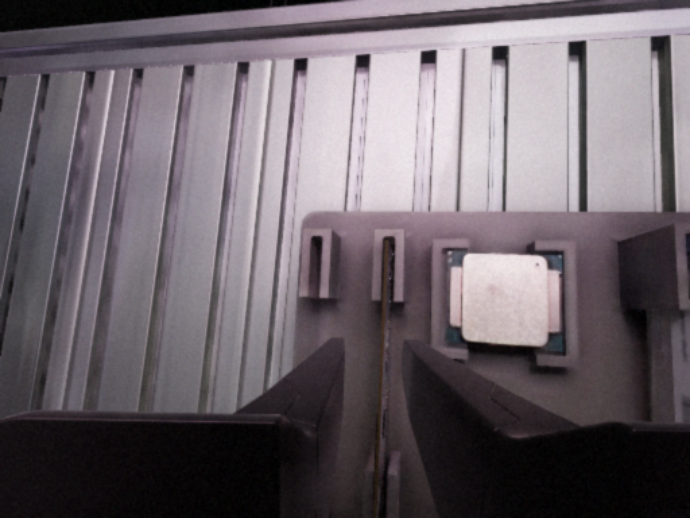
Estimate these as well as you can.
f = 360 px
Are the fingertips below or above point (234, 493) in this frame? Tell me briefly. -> In the frame, the fingertips are above point (234, 493).
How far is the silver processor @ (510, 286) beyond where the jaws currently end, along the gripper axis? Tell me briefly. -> Approx. 63 millimetres.
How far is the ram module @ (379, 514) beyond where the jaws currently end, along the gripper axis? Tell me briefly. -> Approx. 32 millimetres.
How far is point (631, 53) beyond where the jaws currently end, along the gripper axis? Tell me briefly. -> Approx. 114 millimetres.
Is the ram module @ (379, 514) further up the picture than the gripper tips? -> No.
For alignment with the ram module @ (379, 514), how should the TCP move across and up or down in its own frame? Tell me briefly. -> It's 8 millimetres right and 96 millimetres down.
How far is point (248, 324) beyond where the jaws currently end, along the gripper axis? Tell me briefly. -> Approx. 103 millimetres.
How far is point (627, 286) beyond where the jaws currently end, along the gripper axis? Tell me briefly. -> Approx. 61 millimetres.
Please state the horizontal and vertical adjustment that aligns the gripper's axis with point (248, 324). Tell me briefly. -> Move the gripper 64 millimetres left and 35 millimetres down.
